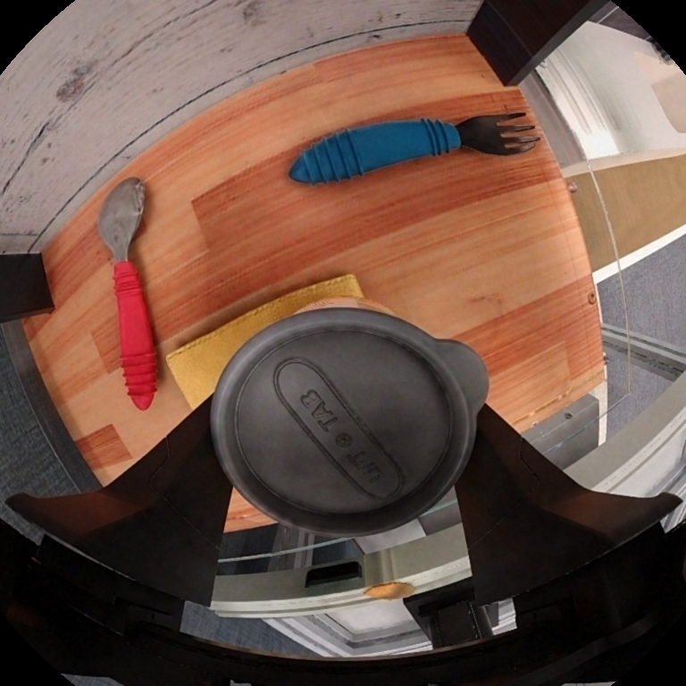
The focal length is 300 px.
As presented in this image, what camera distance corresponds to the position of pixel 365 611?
268mm

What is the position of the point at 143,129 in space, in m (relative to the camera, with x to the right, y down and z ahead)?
(-0.106, -0.113, 0.105)

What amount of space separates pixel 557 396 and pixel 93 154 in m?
0.306

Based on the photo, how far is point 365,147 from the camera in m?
0.111

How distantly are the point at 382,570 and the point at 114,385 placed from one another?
0.258 metres

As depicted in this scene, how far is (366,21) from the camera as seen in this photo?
0.087 m

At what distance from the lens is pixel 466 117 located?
4.69 inches

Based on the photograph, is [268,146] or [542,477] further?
[268,146]

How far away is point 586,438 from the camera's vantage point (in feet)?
1.211

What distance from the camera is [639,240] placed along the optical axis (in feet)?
0.660

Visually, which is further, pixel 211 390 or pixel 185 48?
pixel 211 390

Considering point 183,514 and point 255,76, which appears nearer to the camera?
point 183,514

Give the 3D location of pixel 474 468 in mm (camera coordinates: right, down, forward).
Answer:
(35, 33, 69)

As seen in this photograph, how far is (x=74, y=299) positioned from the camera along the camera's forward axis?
0.143m

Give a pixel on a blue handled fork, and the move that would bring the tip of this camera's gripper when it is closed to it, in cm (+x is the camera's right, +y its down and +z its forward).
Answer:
[482,138], offset (7.5, -12.1, 2.2)

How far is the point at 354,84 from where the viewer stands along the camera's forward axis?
0.381ft

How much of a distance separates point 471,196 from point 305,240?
0.087 metres

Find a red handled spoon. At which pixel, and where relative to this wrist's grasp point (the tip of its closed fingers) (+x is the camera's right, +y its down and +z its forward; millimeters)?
[136, 355], offset (-112, -8, 40)

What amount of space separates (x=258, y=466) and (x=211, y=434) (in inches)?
0.66
